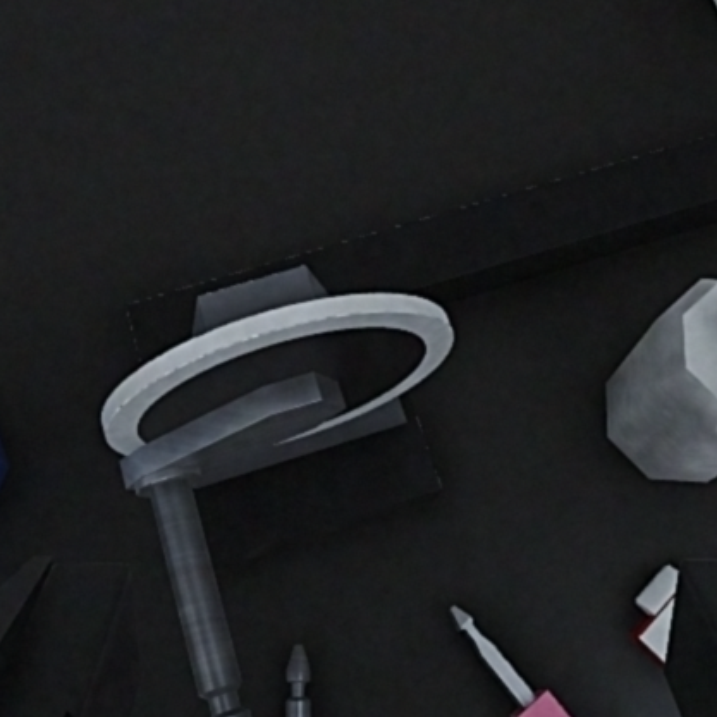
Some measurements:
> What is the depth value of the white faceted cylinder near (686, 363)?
Maybe 25.5 centimetres.
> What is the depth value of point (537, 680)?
Maybe 29.6 centimetres.
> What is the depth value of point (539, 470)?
Maybe 31.7 centimetres.
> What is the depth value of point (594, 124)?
Maybe 36.1 centimetres.
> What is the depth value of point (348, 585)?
Maybe 30.6 centimetres.
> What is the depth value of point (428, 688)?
Maybe 29.5 centimetres.
